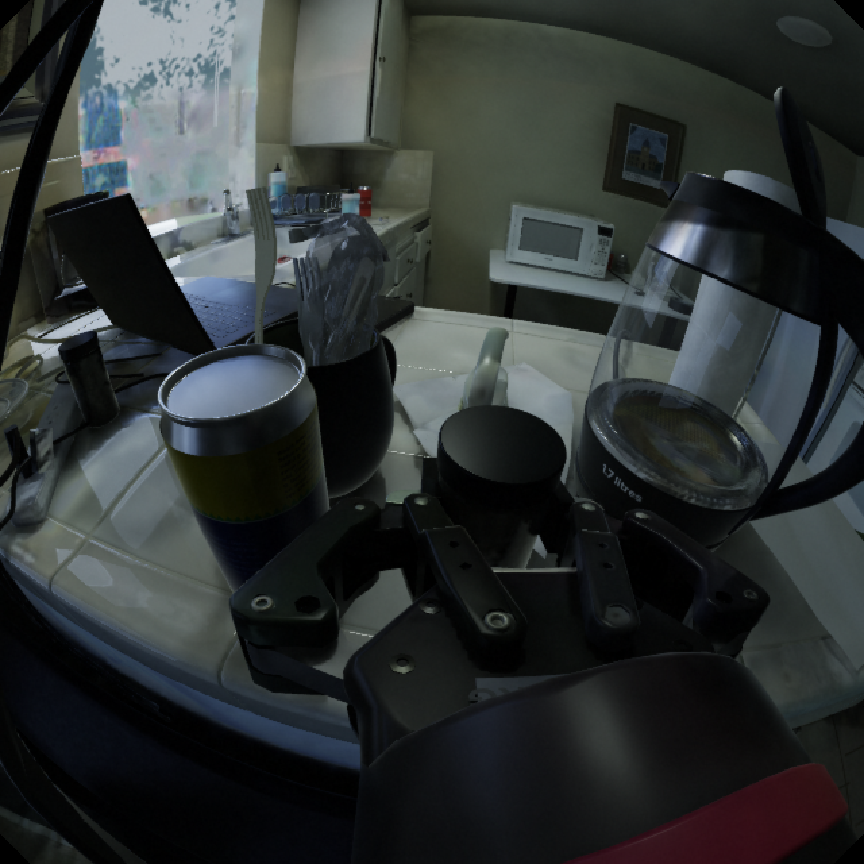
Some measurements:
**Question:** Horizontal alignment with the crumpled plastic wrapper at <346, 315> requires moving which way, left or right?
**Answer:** It's left for the crumpled plastic wrapper at <346, 315>.

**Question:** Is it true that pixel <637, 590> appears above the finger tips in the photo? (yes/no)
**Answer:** No.

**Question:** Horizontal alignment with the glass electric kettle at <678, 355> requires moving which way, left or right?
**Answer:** It's right for the glass electric kettle at <678, 355>.

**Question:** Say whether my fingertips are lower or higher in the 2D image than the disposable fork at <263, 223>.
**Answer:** The fingertips are lower in the 2D image.

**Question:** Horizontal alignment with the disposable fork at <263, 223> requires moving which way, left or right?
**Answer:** It's left for the disposable fork at <263, 223>.

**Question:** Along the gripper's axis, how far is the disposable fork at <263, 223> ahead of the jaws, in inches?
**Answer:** Something like 2.0 inches.

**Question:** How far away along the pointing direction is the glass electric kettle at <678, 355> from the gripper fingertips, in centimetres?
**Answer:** Still 3.1 centimetres.

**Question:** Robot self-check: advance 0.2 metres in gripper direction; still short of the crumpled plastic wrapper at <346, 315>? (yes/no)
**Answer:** No.

